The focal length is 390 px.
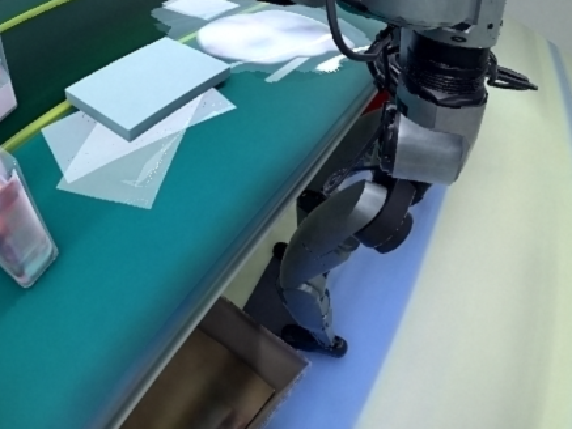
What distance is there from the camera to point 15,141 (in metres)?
0.409

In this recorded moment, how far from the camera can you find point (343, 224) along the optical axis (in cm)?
59.4

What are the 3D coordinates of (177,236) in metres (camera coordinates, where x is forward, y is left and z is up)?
(0.380, 0.110, -0.022)

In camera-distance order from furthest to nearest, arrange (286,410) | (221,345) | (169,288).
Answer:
(286,410)
(221,345)
(169,288)

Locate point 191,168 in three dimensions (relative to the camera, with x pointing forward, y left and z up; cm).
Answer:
(43.9, 11.0, 5.4)

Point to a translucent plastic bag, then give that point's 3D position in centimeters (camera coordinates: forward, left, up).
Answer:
(75, 134), at (42.9, 26.6, 10.0)

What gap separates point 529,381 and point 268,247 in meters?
1.093

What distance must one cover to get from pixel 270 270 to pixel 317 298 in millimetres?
427

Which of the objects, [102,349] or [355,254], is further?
[355,254]

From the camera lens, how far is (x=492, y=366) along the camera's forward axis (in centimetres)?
115.7

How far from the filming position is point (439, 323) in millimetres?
1236

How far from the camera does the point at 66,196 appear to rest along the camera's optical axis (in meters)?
0.379

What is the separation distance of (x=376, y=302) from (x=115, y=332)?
1.061 meters

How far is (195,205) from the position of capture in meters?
0.407

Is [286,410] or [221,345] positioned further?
[286,410]

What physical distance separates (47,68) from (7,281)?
0.384 m

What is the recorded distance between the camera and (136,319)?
0.319 metres

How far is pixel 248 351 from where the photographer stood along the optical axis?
28.00 inches
